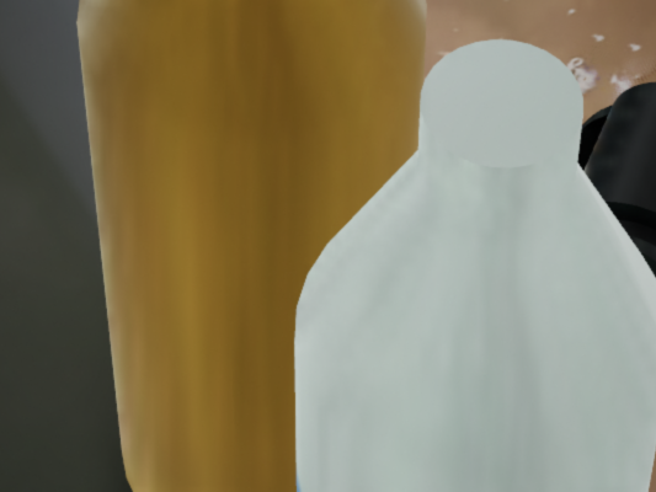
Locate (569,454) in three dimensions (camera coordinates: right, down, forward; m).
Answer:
(0.044, 0.038, 0.538)

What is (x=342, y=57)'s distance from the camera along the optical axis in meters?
0.580

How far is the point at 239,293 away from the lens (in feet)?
2.050

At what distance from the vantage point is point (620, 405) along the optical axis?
0.541m

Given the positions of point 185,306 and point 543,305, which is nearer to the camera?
point 543,305

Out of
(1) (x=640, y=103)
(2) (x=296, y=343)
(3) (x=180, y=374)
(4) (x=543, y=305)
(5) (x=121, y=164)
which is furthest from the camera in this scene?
(1) (x=640, y=103)

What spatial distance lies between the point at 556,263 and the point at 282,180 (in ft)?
0.301

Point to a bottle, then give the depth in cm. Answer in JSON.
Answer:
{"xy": [441, 313], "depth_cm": 52.1}

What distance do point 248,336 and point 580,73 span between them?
738 millimetres

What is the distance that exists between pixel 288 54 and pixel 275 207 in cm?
3.9

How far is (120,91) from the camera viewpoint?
589 millimetres

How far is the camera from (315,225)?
60.9 centimetres

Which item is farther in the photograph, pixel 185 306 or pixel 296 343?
pixel 185 306

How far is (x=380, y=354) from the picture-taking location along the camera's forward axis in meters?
0.533

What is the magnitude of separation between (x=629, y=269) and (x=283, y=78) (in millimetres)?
83

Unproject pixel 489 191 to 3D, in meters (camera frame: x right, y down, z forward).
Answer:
(0.027, -0.009, 0.500)

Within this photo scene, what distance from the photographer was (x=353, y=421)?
54.2 cm

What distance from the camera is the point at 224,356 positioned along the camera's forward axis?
645mm
